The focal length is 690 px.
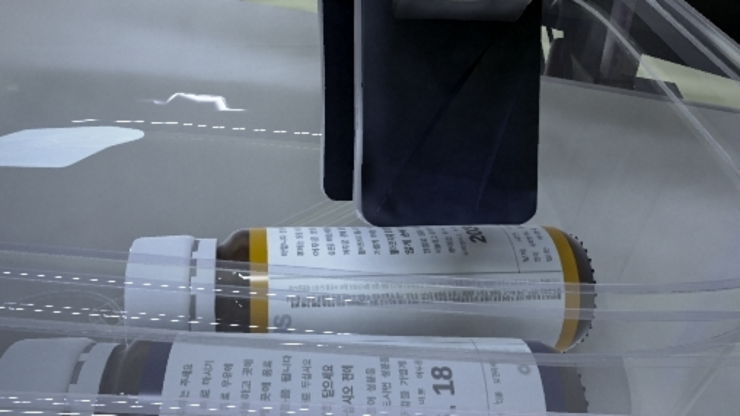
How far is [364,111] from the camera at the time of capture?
77 millimetres

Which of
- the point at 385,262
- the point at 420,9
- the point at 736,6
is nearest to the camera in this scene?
the point at 420,9

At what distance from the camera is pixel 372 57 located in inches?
3.03

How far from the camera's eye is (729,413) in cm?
12.5

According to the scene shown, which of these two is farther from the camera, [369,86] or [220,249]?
[220,249]

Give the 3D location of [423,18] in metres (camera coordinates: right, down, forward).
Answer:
(0.006, -0.021, 0.078)

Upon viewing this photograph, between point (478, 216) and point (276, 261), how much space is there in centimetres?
4.0

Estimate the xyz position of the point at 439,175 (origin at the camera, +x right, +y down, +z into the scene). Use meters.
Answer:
(0.008, -0.004, 0.080)

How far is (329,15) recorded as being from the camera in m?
0.120

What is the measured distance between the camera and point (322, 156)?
0.124 m

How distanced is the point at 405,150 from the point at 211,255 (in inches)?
1.79

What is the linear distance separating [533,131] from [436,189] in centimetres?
1.4

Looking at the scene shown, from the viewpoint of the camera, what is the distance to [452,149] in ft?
0.263

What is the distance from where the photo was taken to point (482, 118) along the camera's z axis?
81mm

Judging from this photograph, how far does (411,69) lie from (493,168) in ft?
0.049

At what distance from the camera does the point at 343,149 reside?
0.122m

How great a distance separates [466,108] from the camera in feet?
0.262

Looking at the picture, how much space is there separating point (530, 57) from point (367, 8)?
20 mm

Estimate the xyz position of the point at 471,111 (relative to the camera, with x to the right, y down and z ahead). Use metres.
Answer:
(0.012, -0.011, 0.080)

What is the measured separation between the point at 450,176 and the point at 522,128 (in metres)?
0.010

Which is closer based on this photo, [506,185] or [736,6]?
[506,185]

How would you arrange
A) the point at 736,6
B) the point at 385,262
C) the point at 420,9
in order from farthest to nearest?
1. the point at 736,6
2. the point at 385,262
3. the point at 420,9
